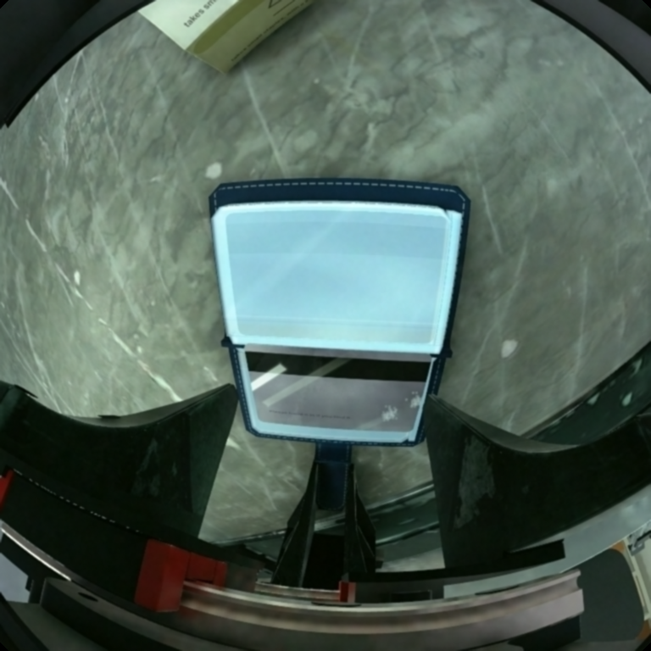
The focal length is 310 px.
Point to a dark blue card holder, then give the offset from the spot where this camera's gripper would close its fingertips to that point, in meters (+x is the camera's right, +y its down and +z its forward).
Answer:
(406, 258), offset (0.029, -0.053, -0.028)

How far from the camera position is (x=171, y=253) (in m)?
0.13

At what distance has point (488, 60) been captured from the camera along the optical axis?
8.1cm

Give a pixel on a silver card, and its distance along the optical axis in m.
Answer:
(348,401), 0.152 m

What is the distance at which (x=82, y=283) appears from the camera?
0.15 m

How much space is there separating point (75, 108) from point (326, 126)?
0.14 meters

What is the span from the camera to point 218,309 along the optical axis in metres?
0.14

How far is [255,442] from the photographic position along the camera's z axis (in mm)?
188

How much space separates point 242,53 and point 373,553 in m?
0.30

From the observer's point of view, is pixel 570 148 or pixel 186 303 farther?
pixel 186 303

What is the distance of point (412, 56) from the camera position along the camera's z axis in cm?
8.6

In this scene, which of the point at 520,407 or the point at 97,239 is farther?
the point at 520,407

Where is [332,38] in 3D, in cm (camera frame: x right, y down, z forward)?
(0.3, -11.1, 8.5)

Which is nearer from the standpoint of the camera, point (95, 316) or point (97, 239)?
point (97, 239)

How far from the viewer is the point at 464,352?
0.14 meters

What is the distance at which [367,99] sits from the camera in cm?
9.7

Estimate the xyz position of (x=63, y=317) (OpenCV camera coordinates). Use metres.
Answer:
(-0.179, -0.005, 0.161)

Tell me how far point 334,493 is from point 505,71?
246 millimetres

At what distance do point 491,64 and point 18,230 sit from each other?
28.4 cm
